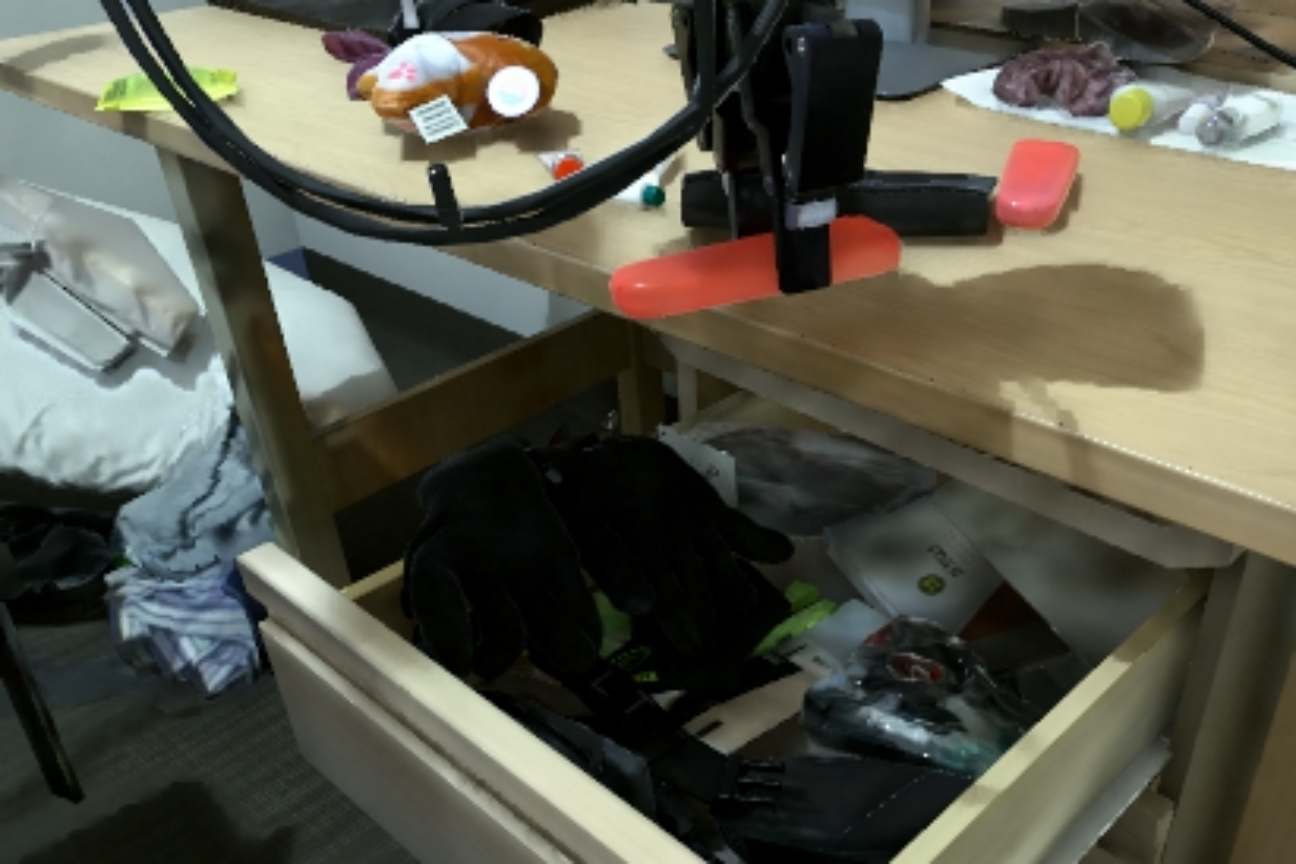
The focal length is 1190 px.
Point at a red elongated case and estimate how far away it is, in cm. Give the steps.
Pixel: (676, 282)
Edge pixels: (612, 295), (775, 263)
Span in pixels = √((775 - 612)² + (295 - 263)²) = 166 px
Real span ≈ 6.6 cm
Distance = focal length · real span / span in pixels = 1190 · 6.6 / 166 = 47.3 cm
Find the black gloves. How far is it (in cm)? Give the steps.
Pixel: (660, 525)
Edge pixels: (404, 567), (750, 519)
Span in pixels = √((750 - 404)² + (567 - 519)²) = 349 px
Real span ≈ 19.2 cm
Distance = focal length · real span / span in pixels = 1190 · 19.2 / 349 = 65.5 cm
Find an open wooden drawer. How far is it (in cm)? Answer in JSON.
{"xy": [436, 774], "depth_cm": 52.6}
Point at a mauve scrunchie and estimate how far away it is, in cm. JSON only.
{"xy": [1057, 80], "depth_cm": 83.7}
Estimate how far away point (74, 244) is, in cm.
155.0
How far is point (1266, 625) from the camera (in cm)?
63.6
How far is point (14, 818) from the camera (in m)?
1.335
